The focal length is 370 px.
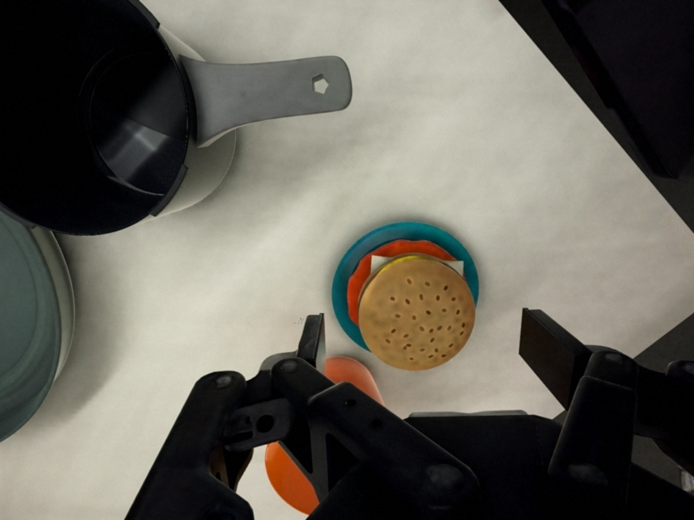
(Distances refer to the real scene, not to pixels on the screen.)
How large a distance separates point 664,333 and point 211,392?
318 millimetres

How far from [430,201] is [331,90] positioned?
11.2 centimetres

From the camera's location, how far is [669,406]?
0.340ft

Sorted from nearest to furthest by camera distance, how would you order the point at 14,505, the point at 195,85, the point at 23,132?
1. the point at 195,85
2. the point at 23,132
3. the point at 14,505

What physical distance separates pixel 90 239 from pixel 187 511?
0.843 ft

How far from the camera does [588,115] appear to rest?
0.236 metres

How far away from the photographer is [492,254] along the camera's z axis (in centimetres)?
26.1

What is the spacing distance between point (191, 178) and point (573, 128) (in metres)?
0.232

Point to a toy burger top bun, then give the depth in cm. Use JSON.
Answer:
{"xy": [432, 306], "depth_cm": 19.9}

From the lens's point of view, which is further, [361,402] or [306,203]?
[306,203]

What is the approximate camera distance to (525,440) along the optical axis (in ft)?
0.276

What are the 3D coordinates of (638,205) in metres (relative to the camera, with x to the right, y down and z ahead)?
(0.195, -0.037, 0.250)

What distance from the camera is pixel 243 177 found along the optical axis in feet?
0.825

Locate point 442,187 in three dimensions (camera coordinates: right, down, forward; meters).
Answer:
(0.064, -0.048, 0.250)

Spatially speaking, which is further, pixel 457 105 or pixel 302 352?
pixel 457 105

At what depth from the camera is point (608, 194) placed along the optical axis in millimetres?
248

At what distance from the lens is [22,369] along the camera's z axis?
0.282m

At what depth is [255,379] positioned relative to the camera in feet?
0.378
